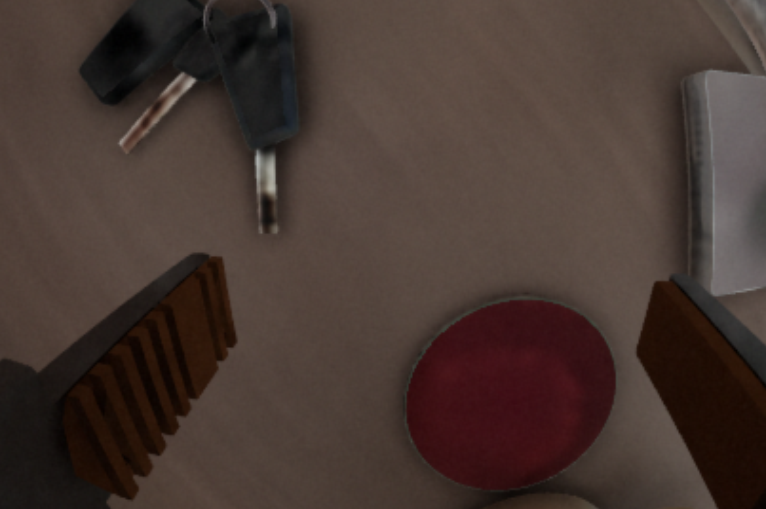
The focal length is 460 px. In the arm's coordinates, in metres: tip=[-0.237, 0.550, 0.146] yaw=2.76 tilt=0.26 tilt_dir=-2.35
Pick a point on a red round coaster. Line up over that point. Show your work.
Red round coaster: at (476, 384)
Where the gripper would land: (414, 235)
Offset right in the picture ~ 0.026 m
Offset up in the picture ~ -0.057 m
Picture right, in the arm's axes = (cos(yaw), sin(yaw)) = (cos(2.76), sin(2.76)) = (-0.928, 0.372)
Picture up, in the arm's axes = (-sin(yaw), cos(yaw)) = (-0.372, -0.928)
Move = offset right * picture right + offset up * picture up = 0.026 * (-0.928, 0.372) + (-0.057) * (-0.372, -0.928) = (-0.003, 0.063) m
Target = tip + move = (-0.237, 0.550) + (-0.003, 0.063) = (-0.240, 0.613) m
Length of the move = sqrt((-0.003)**2 + 0.063**2) = 0.063 m
Lined up before the move (within 0.02 m)? 0.063 >= 0.02, so no
